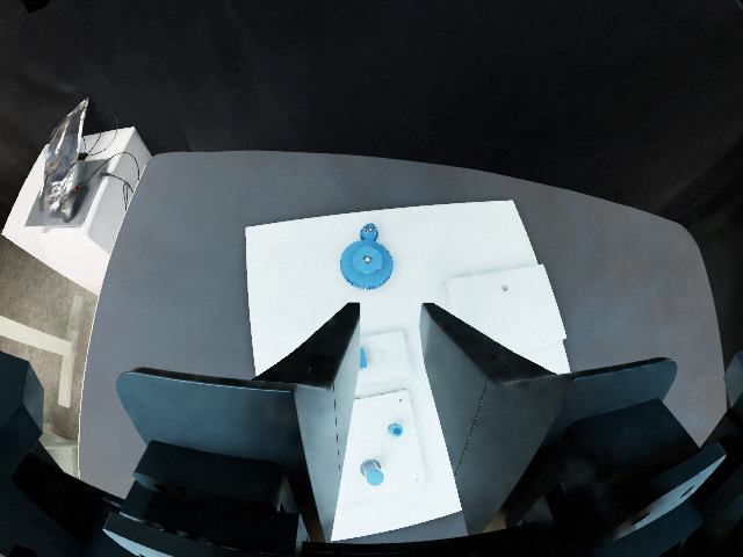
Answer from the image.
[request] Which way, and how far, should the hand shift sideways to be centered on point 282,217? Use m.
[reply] left: 0.115 m
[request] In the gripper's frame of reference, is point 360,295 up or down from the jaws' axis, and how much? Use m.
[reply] down: 0.111 m
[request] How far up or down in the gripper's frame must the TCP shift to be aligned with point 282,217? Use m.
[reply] down: 0.034 m
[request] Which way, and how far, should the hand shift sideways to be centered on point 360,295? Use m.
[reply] left: 0.014 m
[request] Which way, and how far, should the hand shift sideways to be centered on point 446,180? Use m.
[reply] right: 0.113 m
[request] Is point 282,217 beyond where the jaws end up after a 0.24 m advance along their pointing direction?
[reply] yes
